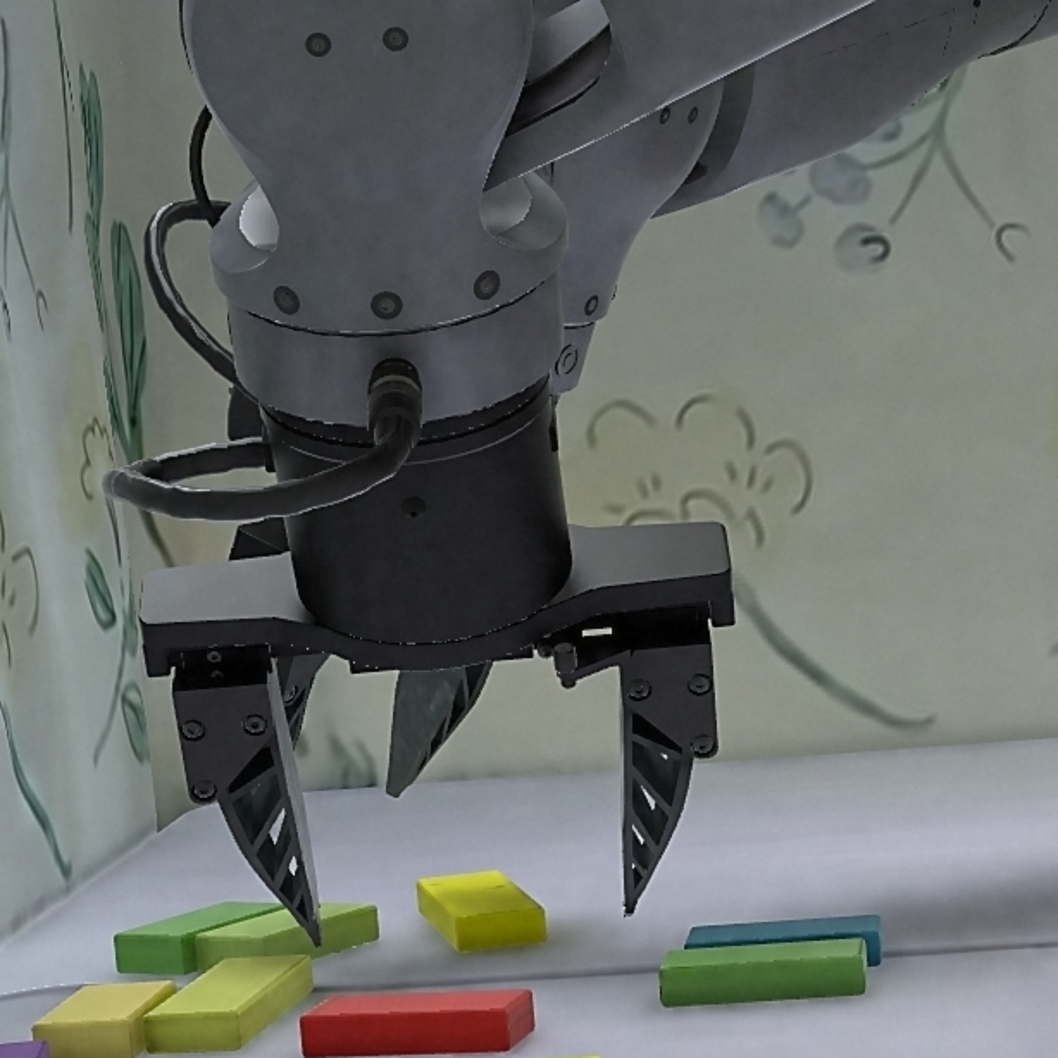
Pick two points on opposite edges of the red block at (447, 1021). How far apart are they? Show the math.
Actual size ≈ 6.7 cm
Edges: (300, 1027), (533, 1019)
Apparent size = sqrt((533 - 300)^2 + (1027 - 1019)^2) = 233 px
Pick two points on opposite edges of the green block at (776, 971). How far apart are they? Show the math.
Actual size ≈ 6.2 cm
Edges: (658, 979), (866, 966)
Apparent size = sqrt((866 - 658)^2 + (979 - 966)^2) = 208 px
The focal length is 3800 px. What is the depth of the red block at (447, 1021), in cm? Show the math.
Depth = focal length * actual size / apparent size = 3800 * 6.7 / 233 = 109.3 cm
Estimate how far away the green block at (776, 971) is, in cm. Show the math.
Depth = focal length * actual size / apparent size = 3800 * 6.2 / 208 = 113.3 cm
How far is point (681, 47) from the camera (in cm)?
78.8
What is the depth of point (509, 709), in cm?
168.6
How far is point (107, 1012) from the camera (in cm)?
111.9
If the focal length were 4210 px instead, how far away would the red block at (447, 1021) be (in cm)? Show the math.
Depth = focal length * actual size / apparent size = 4210 * 6.7 / 233 = 121.1 cm
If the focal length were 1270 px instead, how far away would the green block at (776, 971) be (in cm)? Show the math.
Depth = focal length * actual size / apparent size = 1270 * 6.2 / 208 = 37.9 cm
